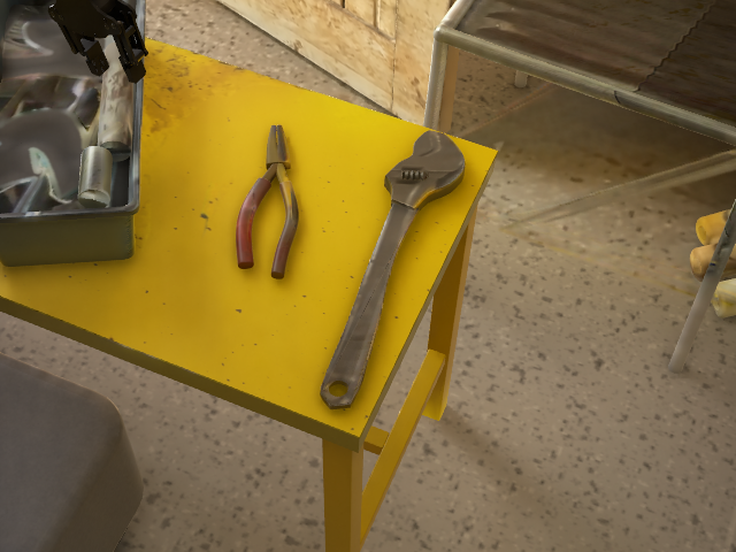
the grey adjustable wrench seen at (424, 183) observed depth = 46.3 in
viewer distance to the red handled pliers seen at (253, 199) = 45.9 in
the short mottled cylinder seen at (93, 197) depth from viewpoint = 41.8 in
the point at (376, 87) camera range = 78.6 in
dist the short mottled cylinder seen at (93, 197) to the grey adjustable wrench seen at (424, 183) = 13.3 in
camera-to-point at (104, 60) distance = 43.1 in
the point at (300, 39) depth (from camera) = 81.4 in
